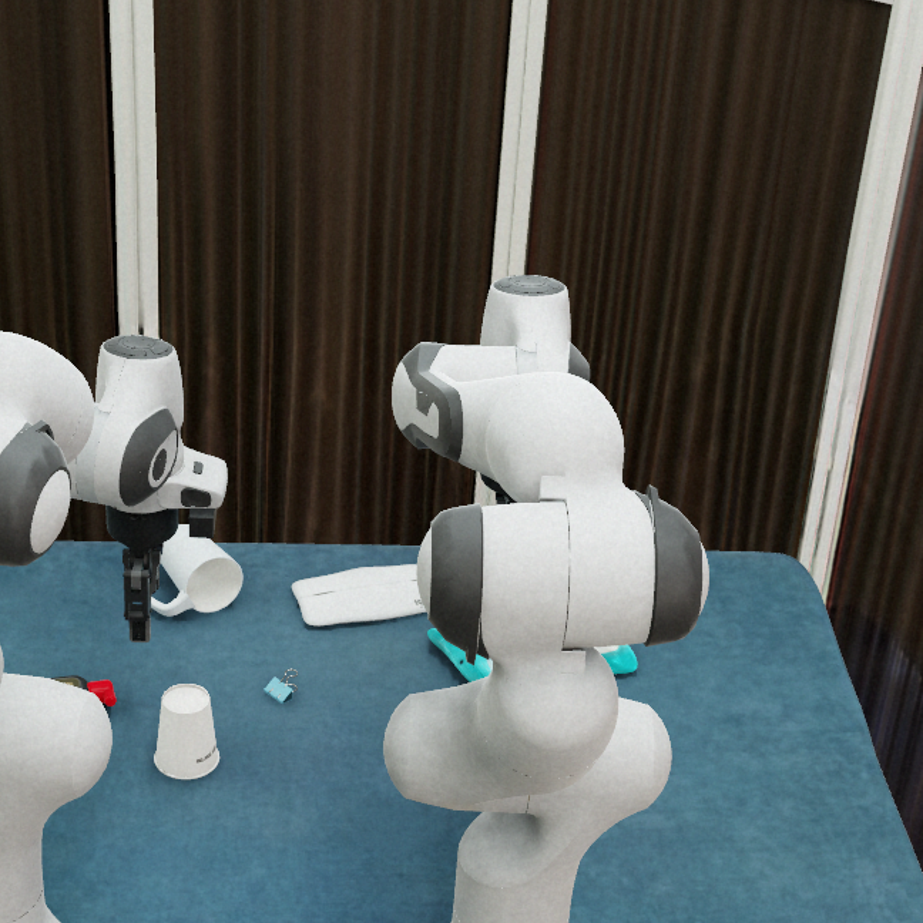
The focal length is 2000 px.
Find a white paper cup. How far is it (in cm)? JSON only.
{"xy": [181, 729], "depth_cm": 221.9}
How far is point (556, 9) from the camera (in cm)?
274.0
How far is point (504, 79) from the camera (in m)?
2.815
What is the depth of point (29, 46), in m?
2.676
